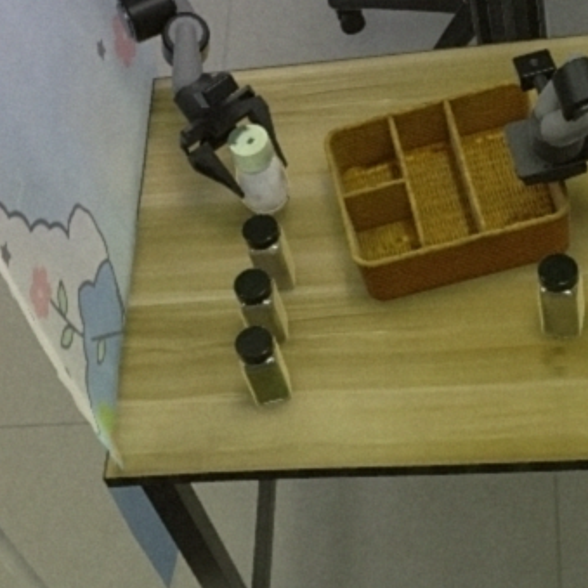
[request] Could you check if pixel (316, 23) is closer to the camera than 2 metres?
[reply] no
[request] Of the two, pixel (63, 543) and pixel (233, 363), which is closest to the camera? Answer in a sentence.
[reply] In the depth comparison of pixel (63, 543) and pixel (233, 363), the closer one is pixel (233, 363).
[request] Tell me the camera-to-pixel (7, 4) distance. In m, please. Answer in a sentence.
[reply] The distance from the camera to pixel (7, 4) is 1.70 metres.
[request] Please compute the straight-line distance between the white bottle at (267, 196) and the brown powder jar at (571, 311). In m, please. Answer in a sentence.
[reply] In the real scene, the white bottle at (267, 196) and the brown powder jar at (571, 311) are separated by 0.38 metres, point to point.
